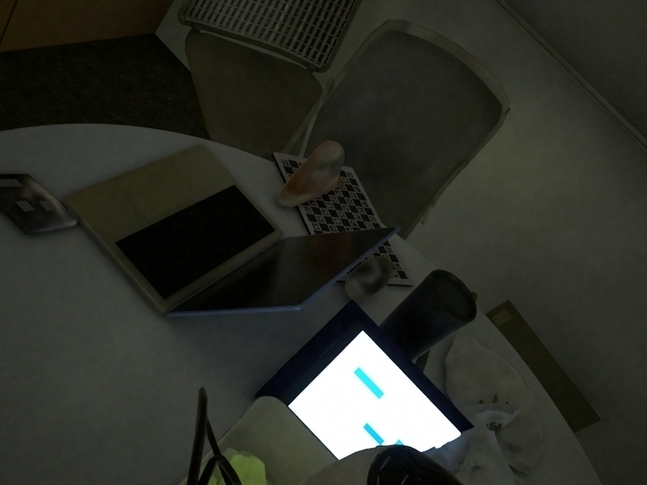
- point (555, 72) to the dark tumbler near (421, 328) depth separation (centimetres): 105.9
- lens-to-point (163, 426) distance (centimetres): 90.4
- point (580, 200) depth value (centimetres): 221.2
